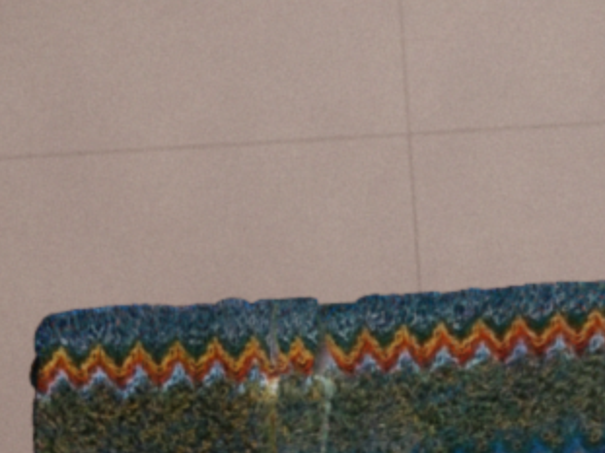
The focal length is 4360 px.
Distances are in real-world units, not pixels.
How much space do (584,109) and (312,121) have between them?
34.2cm

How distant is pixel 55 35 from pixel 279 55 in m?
0.283

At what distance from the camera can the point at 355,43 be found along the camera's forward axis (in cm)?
549.8

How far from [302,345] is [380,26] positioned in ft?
2.991

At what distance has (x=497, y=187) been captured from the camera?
5.448 metres

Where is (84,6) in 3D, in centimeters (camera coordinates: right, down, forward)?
(-27.5, -27.7, 551.4)

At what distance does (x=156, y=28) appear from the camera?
18.063ft

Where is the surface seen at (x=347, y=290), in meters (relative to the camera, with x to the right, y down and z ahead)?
(0.055, 0.080, 5.414)

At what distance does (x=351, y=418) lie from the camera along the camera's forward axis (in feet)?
15.282

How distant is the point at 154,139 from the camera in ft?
17.938

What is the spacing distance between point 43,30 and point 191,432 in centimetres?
99.2

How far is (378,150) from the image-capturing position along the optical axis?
17.918 ft

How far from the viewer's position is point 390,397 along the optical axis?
4665 millimetres

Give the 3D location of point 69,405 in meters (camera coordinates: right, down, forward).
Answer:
(-0.249, 0.191, 4.664)

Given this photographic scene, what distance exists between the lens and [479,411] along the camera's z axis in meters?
4.660

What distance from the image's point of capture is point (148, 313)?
4.690 meters

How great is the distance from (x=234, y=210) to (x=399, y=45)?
0.981 feet

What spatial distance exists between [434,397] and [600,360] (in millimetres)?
182
